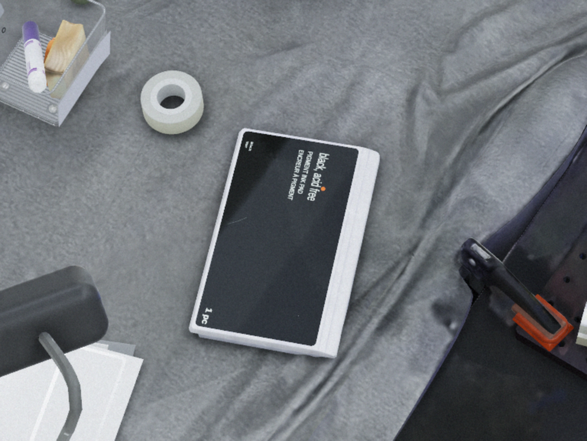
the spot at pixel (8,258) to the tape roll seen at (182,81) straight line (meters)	0.22
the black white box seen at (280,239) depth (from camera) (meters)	1.50
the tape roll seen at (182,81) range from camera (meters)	1.57
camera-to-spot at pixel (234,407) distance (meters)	1.46
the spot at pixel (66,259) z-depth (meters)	1.52
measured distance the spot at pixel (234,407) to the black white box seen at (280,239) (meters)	0.15
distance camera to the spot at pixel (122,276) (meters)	1.51
